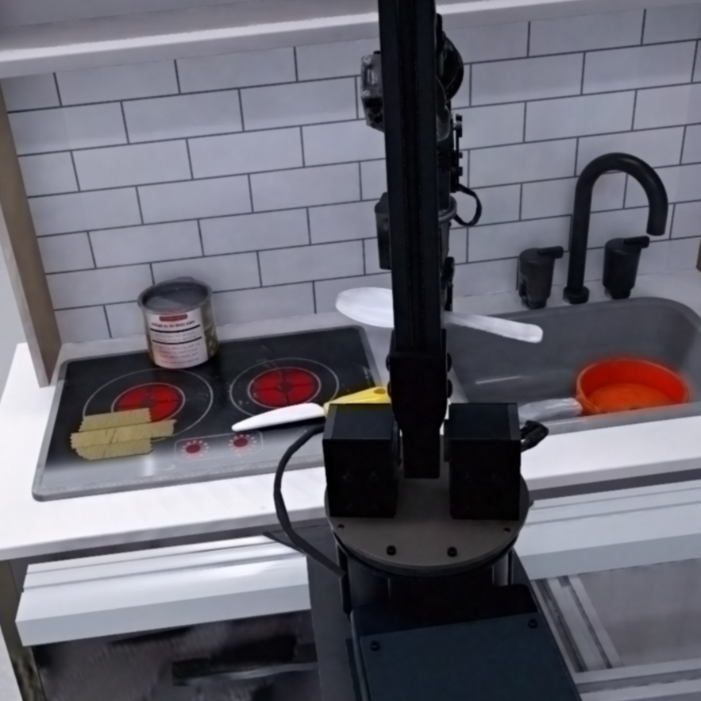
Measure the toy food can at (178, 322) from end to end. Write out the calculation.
True size: about 6.2 cm
Edge pixels: (144, 330), (214, 315)
Size in pixels = sqrt((214 - 144)^2 + (330 - 315)^2) = 72 px
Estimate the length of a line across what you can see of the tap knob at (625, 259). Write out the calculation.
True size: about 5.0 cm
Edge pixels: (624, 291), (627, 237)
Size in pixels = sqrt((627 - 624)^2 + (291 - 237)^2) = 54 px
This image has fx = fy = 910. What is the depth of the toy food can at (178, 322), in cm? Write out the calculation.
Distance = focal length * true size / size in pixels = 910 * 6.2 / 72 = 78.4 cm
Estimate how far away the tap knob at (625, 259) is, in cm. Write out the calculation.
Distance = focal length * true size / size in pixels = 910 * 5.0 / 54 = 84.3 cm
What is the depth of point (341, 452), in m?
0.430
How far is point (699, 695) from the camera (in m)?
0.446
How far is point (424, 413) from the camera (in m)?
0.414
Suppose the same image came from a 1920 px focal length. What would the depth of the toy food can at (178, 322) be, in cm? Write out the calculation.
Distance = focal length * true size / size in pixels = 1920 * 6.2 / 72 = 165.3 cm
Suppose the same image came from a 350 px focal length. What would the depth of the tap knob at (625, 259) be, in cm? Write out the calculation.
Distance = focal length * true size / size in pixels = 350 * 5.0 / 54 = 32.4 cm
